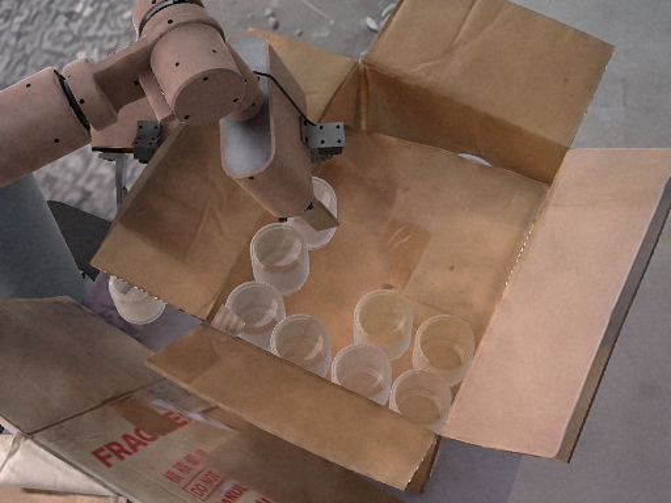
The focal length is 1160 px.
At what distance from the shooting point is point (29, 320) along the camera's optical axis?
123.8 centimetres

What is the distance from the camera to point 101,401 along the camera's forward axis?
3.838ft

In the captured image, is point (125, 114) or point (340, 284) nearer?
point (340, 284)

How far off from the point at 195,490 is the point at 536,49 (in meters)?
0.602

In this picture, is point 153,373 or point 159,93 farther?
point 153,373

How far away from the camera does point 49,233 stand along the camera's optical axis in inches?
71.56

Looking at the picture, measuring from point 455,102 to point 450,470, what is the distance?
0.410 meters

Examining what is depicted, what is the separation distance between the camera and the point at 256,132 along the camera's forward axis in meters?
1.033

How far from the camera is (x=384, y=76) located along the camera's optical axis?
130.0 centimetres

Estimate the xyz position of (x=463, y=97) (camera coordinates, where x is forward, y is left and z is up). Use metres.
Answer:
(1.268, -0.139, 0.168)

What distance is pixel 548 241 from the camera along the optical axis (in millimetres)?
1172

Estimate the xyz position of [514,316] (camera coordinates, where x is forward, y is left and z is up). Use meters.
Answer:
(1.136, -0.175, -0.063)

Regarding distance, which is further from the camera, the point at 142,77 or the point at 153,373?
the point at 153,373

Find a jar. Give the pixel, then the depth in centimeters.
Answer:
(275,256), 119.8 centimeters

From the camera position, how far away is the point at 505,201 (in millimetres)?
1292

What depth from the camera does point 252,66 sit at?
41.87 inches

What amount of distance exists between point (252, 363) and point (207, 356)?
46 millimetres

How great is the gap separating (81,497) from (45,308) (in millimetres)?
348
